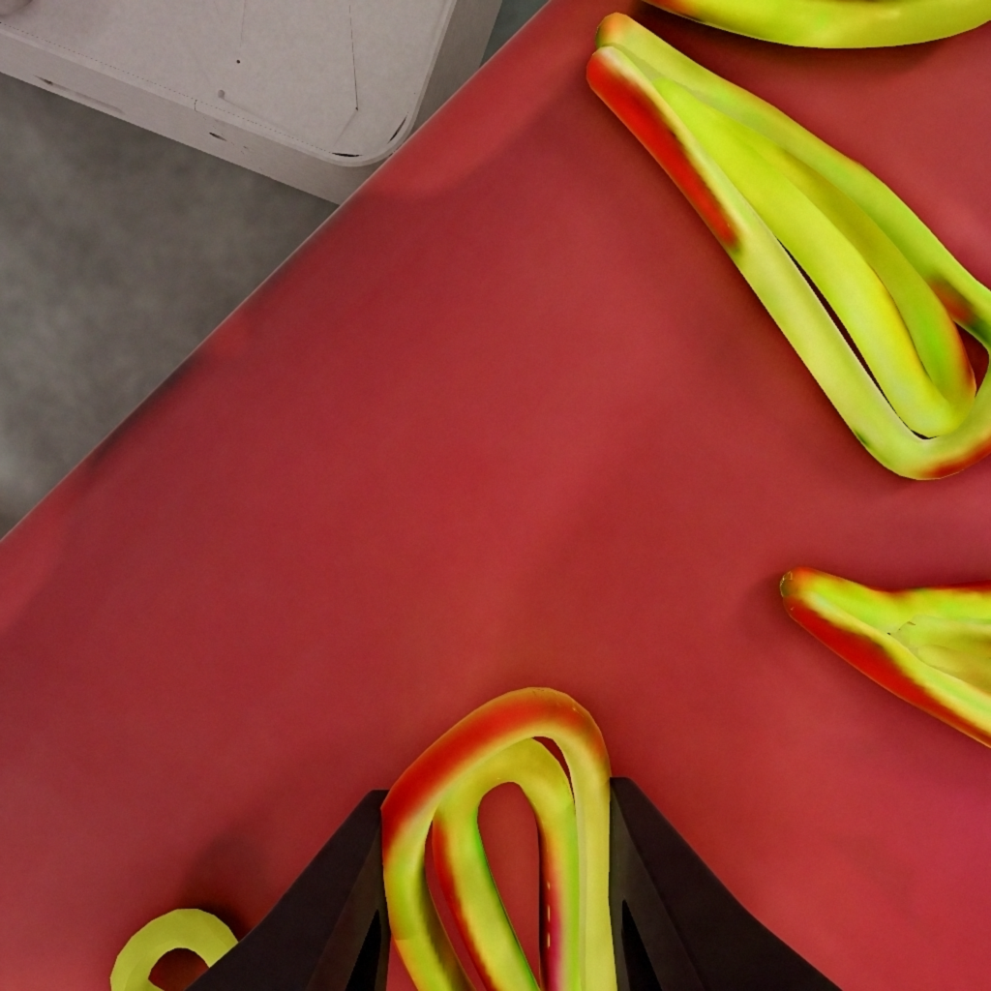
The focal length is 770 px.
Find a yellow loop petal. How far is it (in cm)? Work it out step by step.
Pixel: (455, 773)
Edge pixels: (382, 843), (608, 838)
Size in pixels = sqrt((608 - 382)^2 + (843 - 838)^2) = 226 px
Real size: about 3.0 cm
Depth = focal length * real size / size in pixels = 770 * 3.0 / 226 = 10.2 cm
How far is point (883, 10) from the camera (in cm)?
9.8
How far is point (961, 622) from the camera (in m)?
0.112
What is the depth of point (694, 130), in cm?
10.0
